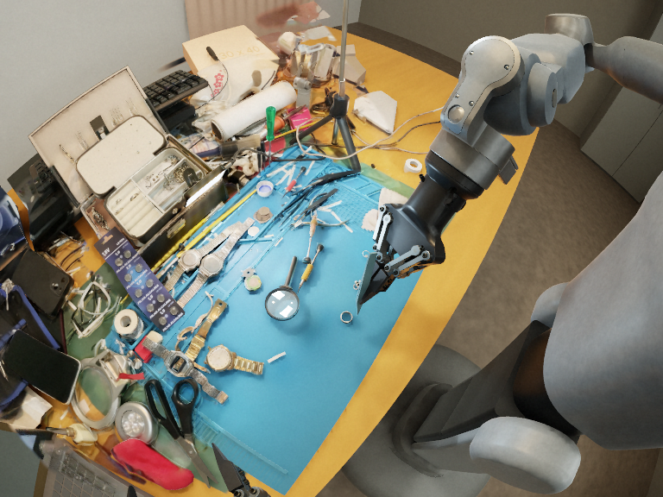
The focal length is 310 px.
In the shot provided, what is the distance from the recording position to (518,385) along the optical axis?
29.5 centimetres

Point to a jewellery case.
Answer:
(105,179)

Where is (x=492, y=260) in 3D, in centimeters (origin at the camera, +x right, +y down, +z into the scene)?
(83.7, 6.1, 144.3)

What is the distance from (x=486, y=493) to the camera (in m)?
0.837

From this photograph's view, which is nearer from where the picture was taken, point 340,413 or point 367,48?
point 340,413

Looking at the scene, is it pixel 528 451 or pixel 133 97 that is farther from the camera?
pixel 133 97

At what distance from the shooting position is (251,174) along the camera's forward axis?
1.857ft

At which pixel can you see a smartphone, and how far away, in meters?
(59,374), 0.302 meters

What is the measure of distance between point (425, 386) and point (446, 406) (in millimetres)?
229

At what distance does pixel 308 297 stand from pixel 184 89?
1.638ft

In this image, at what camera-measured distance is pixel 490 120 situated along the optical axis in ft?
0.797

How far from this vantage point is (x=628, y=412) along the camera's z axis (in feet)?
0.419

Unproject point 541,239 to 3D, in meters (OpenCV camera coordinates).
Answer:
(1.284, -0.055, 1.566)

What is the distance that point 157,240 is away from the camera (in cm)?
42.0

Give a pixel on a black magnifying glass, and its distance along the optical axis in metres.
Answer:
(278, 306), 0.429 metres

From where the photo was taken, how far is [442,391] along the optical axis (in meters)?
0.756

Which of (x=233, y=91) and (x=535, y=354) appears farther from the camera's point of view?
(x=233, y=91)

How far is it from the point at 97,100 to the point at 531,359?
777 millimetres

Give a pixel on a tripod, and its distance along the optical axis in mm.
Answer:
(338,111), 564 mm

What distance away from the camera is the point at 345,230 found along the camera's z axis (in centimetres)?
52.7

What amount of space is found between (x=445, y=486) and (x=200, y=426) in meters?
0.756
